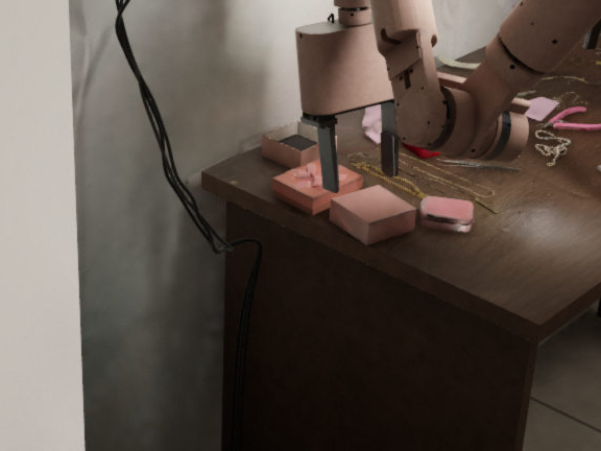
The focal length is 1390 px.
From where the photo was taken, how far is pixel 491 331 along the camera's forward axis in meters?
1.583

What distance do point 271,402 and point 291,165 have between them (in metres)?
0.336

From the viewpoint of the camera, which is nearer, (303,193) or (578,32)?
(578,32)

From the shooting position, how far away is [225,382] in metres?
1.944

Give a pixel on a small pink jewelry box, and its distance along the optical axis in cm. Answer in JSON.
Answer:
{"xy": [458, 217], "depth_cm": 164.7}

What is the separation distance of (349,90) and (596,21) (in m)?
0.331

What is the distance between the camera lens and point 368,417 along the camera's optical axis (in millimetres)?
1771

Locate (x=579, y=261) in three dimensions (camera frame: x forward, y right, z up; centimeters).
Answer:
(160.8, 32.5, -4.2)

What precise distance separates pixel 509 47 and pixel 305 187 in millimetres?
390

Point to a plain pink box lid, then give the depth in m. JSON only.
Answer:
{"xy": [363, 208], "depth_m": 1.638}

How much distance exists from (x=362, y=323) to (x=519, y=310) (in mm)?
269

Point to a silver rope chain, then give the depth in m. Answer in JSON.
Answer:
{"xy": [558, 148], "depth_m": 1.865}

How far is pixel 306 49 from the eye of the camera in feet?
5.105

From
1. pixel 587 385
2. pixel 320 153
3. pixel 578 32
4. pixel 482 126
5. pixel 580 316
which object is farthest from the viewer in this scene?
pixel 580 316

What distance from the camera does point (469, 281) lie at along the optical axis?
5.109 feet

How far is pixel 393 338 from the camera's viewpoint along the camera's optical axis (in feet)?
5.554

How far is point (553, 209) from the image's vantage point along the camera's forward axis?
1723 millimetres

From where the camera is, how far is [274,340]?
1.843 meters

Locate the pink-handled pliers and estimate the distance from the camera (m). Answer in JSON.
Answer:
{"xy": [553, 123], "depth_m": 1.946}

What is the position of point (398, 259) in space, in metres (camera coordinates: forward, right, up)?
(1.594, 0.112, -0.039)

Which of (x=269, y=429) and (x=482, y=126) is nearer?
(x=482, y=126)
